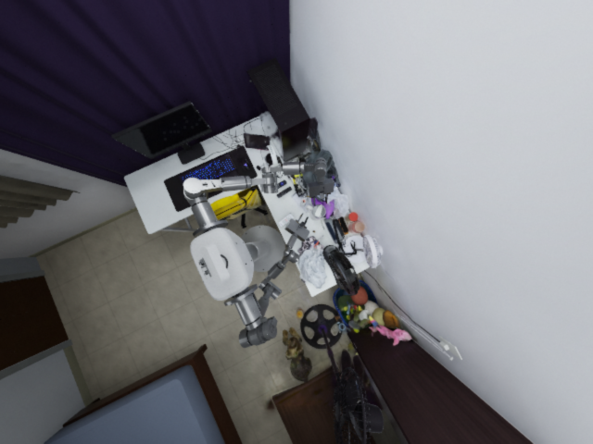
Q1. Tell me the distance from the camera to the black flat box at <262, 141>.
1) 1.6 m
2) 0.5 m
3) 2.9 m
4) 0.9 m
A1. 1)

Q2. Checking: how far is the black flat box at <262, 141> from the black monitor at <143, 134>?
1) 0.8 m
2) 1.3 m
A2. 1)

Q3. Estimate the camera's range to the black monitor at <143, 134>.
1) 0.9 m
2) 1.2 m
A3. 2)

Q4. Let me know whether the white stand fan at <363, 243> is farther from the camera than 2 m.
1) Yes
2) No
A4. 2)

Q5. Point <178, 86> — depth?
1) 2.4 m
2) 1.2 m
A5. 2)

